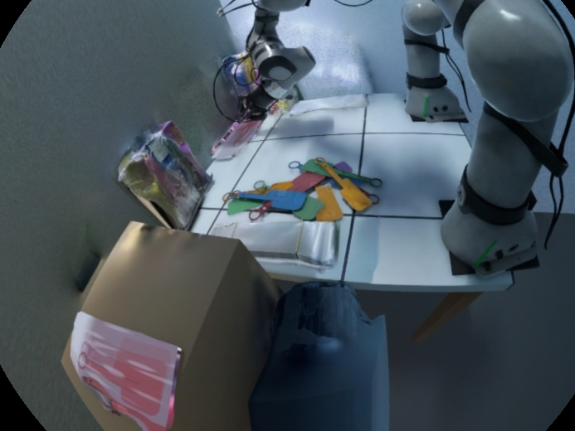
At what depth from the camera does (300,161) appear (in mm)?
639

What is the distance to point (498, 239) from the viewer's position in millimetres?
241

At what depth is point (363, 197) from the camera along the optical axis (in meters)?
0.475

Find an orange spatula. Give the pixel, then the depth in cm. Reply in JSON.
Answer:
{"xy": [357, 195], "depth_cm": 48.2}

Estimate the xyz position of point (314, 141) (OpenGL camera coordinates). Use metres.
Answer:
(0.082, 0.230, -0.689)

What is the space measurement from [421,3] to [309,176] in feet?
1.806

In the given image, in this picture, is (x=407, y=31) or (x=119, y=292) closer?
(x=119, y=292)

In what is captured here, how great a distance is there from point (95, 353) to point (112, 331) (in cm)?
5.8

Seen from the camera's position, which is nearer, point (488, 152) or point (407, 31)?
point (488, 152)

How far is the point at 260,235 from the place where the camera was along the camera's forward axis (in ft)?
1.553

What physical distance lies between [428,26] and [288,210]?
589 mm

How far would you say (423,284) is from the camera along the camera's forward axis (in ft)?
1.072

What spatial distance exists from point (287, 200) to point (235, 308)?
0.288 m

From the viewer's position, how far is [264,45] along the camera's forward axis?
49.5cm

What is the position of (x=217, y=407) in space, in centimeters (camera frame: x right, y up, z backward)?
(-10.4, -28.0, -24.5)

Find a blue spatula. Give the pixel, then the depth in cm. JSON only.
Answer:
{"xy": [294, 200], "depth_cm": 51.8}

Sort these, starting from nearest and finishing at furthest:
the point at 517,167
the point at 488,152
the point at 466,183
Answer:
the point at 517,167
the point at 488,152
the point at 466,183

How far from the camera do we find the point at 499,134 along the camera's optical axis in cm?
17.9

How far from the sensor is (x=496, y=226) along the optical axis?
0.239 meters
